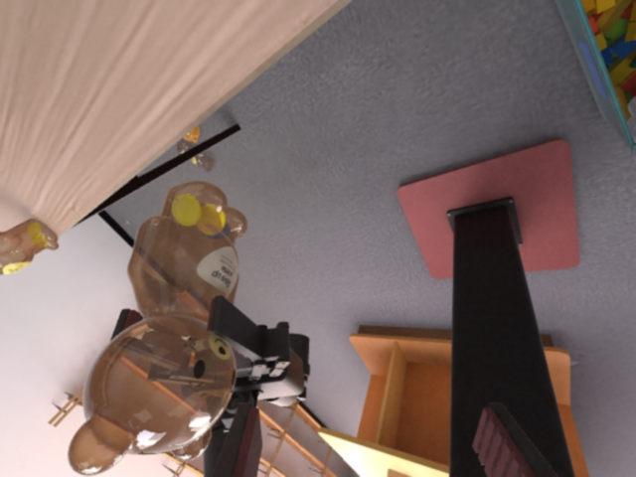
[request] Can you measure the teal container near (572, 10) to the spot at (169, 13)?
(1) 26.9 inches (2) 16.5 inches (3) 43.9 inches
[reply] (1)
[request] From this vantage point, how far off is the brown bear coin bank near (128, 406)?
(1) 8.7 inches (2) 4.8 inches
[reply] (2)
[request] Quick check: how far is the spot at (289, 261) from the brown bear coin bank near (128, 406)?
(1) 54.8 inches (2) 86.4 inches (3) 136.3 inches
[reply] (1)
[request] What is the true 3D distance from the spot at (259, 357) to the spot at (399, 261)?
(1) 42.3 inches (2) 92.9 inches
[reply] (1)
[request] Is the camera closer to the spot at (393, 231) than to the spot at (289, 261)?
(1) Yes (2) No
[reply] (1)
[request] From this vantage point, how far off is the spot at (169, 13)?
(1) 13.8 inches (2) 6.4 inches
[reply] (2)
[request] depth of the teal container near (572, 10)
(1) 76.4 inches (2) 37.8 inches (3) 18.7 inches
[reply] (3)
